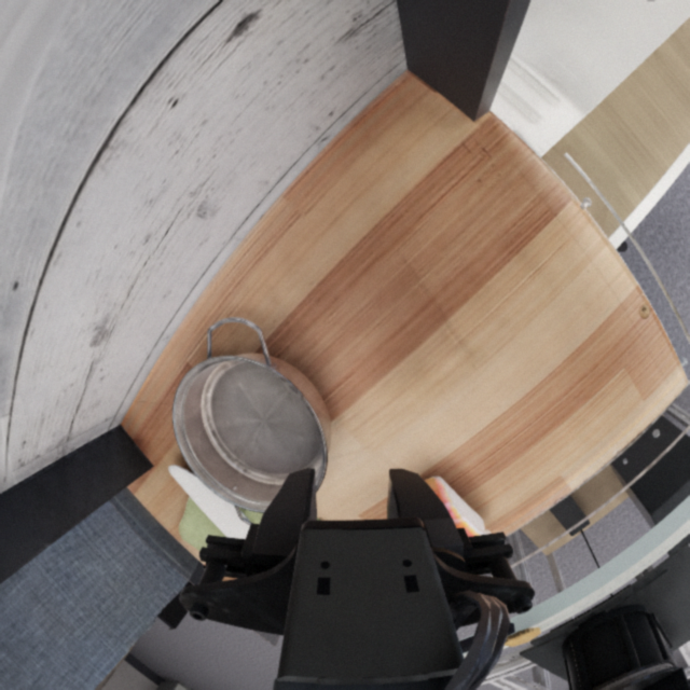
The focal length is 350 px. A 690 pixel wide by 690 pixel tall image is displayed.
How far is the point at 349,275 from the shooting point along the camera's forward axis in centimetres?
18.1

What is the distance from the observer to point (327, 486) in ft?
0.701

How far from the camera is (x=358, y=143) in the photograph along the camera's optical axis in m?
0.165

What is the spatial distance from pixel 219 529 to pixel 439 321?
0.223 metres

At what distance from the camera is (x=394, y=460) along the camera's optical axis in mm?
199

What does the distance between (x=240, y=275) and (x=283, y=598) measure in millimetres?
167

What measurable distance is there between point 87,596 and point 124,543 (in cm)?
6.7

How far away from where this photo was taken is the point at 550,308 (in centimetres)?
16.1

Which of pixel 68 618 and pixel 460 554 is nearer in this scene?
pixel 460 554

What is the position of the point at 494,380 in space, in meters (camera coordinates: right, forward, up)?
(0.080, 0.176, -0.019)

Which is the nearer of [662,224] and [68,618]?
[68,618]

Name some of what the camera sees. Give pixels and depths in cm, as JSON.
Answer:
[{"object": "silver metal pot", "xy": [222, 438], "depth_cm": 22.2}]

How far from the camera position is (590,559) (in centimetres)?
79.5

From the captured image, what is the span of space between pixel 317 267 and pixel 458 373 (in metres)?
0.094

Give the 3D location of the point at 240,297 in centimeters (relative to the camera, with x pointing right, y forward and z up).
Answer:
(-6.1, 19.8, 2.8)

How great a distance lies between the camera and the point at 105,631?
0.167m

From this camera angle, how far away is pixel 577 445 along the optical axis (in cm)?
17.2

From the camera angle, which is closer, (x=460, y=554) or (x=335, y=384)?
(x=460, y=554)
